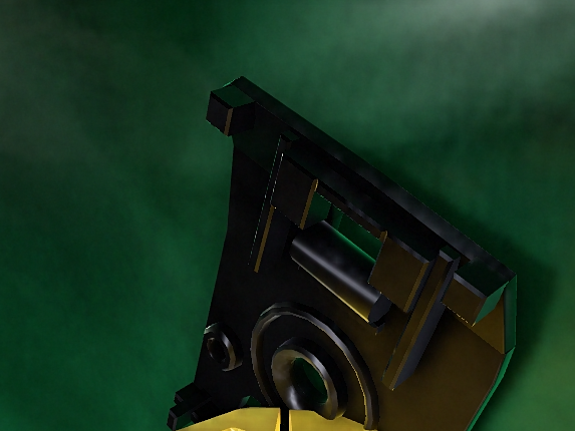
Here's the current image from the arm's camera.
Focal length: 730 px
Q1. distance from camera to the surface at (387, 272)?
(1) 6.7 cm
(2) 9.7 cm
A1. (1)

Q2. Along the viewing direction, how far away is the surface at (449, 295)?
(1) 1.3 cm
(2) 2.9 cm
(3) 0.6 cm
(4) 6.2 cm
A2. (4)

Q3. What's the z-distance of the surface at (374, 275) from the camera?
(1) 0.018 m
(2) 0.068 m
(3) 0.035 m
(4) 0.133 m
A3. (2)

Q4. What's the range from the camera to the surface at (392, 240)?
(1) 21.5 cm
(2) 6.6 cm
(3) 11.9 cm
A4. (2)

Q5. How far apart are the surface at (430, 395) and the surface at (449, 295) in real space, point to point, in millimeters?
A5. 18 mm

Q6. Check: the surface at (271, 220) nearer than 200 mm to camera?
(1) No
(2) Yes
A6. (2)

